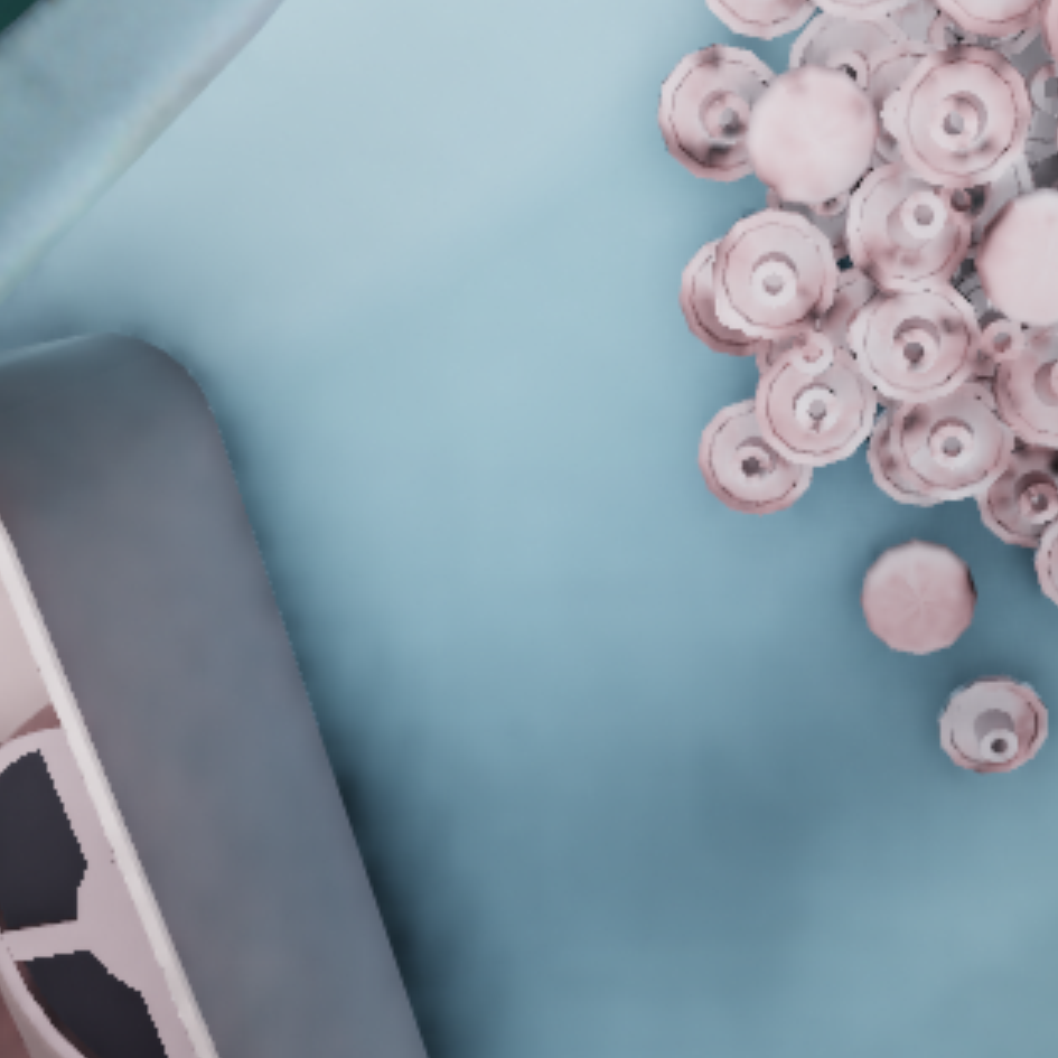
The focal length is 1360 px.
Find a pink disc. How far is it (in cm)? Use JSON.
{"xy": [1012, 737], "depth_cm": 19.4}
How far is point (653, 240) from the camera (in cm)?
17.8
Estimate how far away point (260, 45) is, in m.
0.170
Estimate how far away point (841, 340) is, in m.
0.176
